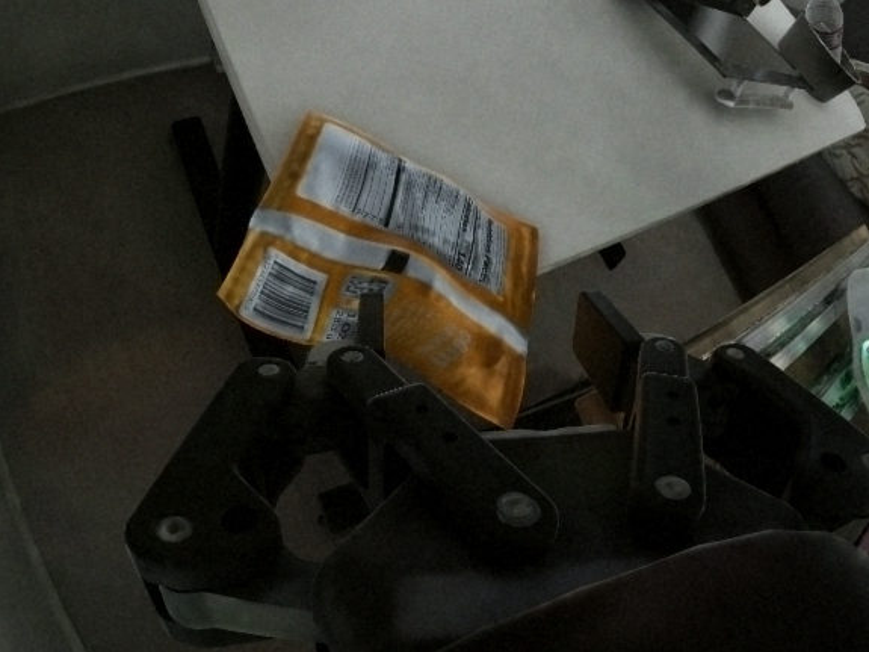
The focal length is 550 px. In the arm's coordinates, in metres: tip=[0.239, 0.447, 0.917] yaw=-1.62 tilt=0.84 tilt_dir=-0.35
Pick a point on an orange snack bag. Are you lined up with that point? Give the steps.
Orange snack bag: pixel (352, 203)
Where the gripper would land if lowered vertically: (246, 476)
Error right in the image ~ -0.024 m (as if seen from straight overhead; perspective puts the point's pixel right of the landing spot)
Error up in the image ~ 0.076 m
Image right, in the arm's axes = (cos(yaw), sin(yaw)) = (cos(-1.62), sin(-1.62)) = (-0.049, -0.999)
Image up, in the arm's axes = (-sin(yaw), cos(yaw)) = (0.999, -0.049)
Move = error right * image right + error up * image up = -0.024 * (-0.049, -0.999) + 0.076 * (0.999, -0.049) = (0.077, 0.020) m
Goal = tip + move = (0.239, 0.447) + (0.077, 0.020) = (0.316, 0.467) m
Distance to move = sqrt(0.077**2 + 0.020**2) = 0.080 m
Lined up (within 0.02 m)? 0.080 >= 0.02, so no
